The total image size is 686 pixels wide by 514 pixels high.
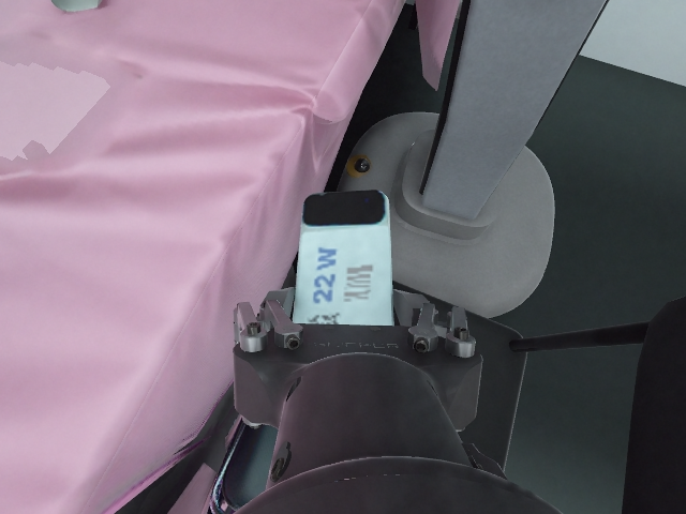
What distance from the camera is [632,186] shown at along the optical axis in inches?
46.74

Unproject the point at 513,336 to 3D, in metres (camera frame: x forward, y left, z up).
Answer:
(0.566, -0.291, -0.136)

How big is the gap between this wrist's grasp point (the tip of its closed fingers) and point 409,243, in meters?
0.55

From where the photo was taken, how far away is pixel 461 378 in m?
0.11

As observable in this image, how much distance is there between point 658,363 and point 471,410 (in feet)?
0.91

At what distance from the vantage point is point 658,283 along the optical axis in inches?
42.20

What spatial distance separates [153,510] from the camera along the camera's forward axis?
39.5cm

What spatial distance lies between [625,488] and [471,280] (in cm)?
49.5

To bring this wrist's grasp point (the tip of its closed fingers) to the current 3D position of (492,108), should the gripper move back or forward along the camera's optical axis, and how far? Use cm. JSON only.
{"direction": "forward", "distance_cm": 20.9}

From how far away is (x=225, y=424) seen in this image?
60.0 centimetres

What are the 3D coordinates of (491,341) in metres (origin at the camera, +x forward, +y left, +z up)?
(0.559, -0.250, -0.143)

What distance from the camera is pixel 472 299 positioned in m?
0.74

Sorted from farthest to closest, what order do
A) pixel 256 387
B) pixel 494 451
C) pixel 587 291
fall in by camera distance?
pixel 587 291 → pixel 494 451 → pixel 256 387

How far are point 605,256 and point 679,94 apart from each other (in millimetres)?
834

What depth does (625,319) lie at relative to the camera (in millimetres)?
1025

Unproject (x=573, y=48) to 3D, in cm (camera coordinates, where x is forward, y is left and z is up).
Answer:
(35.4, -24.3, 22.1)

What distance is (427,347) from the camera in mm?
117

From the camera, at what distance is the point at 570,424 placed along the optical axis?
915 millimetres

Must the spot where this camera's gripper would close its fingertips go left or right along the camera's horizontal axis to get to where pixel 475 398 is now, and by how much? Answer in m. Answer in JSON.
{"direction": "right", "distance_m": 0.049}

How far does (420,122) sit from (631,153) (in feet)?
2.99

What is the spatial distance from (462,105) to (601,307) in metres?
0.93

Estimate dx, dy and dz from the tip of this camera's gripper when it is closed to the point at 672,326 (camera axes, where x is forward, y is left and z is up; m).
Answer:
(0.054, -0.279, -0.033)

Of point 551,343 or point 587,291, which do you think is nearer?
point 551,343

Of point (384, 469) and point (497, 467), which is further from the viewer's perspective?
point (497, 467)

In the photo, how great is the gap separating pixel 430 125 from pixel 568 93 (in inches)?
32.77

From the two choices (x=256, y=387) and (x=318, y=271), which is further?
(x=318, y=271)

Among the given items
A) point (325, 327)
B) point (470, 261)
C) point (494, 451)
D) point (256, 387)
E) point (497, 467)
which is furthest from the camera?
point (470, 261)
